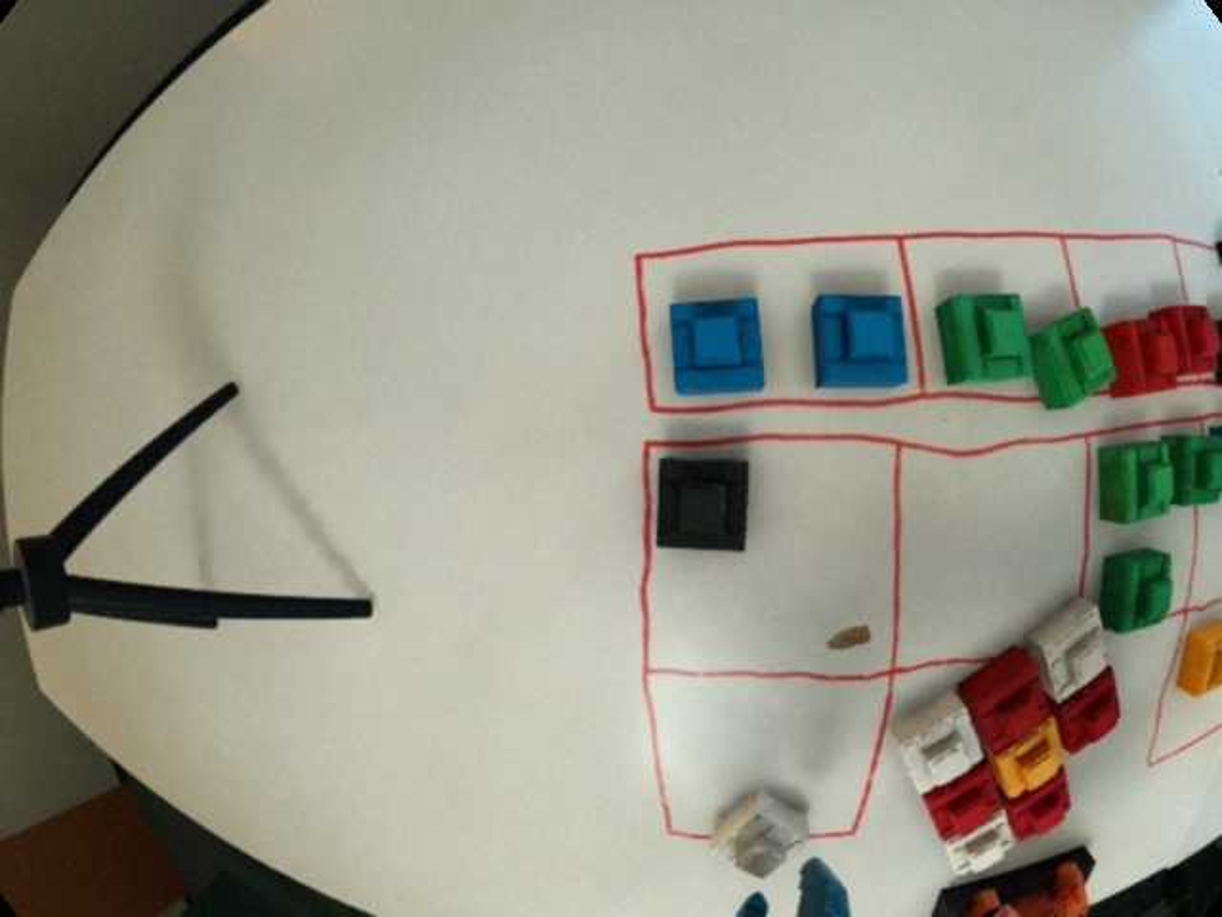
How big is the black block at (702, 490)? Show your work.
Actual size ≈ 3.2 cm
Edges: (701, 550), (704, 458)
Size in the image = sqrt((704 - 701)^2 + (550 - 458)^2) = 92 px
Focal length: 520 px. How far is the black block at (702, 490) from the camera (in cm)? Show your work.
Depth = focal length * actual size / size in the image = 520 * 3.2 / 92 = 18.1 cm
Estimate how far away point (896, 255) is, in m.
0.177
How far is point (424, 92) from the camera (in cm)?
22.6
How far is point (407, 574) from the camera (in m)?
0.232
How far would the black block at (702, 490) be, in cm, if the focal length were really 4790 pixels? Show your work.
Depth = focal length * actual size / size in the image = 4790 * 3.2 / 92 = 166.6 cm
